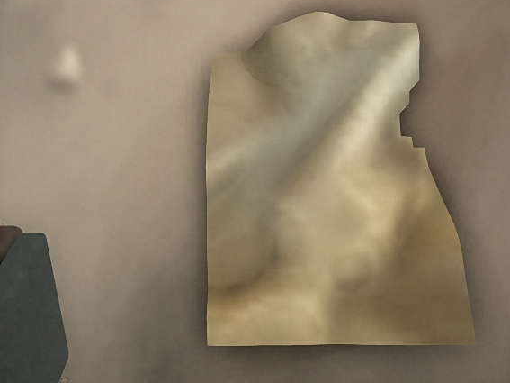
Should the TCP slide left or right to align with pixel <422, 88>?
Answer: Right
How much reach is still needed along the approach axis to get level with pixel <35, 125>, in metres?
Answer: ~0.059 metres
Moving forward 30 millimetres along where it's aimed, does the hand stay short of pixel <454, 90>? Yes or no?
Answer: Yes
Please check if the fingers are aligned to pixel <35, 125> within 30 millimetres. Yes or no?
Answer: No
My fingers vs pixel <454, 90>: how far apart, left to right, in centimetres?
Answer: 3.5 centimetres to the right
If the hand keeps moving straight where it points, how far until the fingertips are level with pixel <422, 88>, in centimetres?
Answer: ~6.4 centimetres
